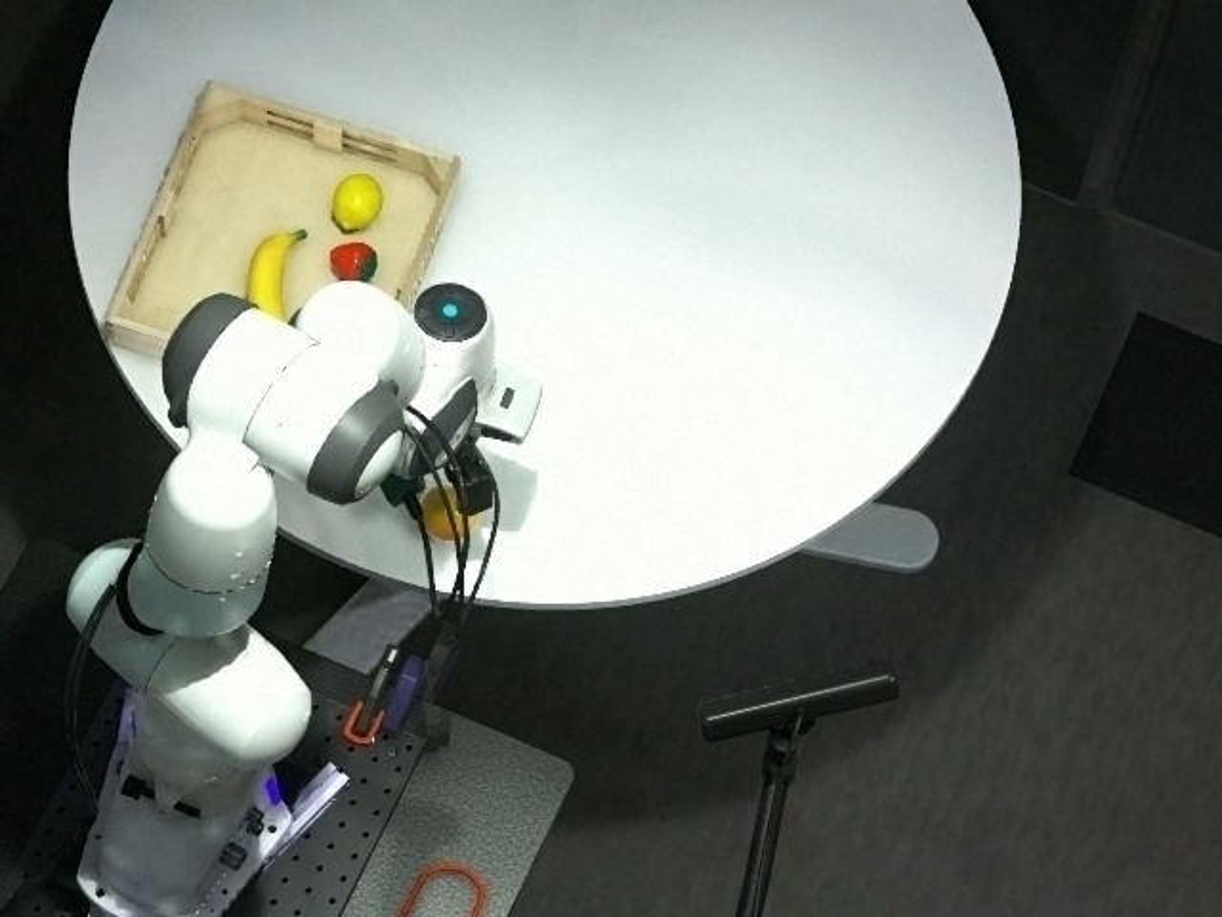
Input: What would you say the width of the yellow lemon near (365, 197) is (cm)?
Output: approximately 5 cm
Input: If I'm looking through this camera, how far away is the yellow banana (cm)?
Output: approximately 456 cm
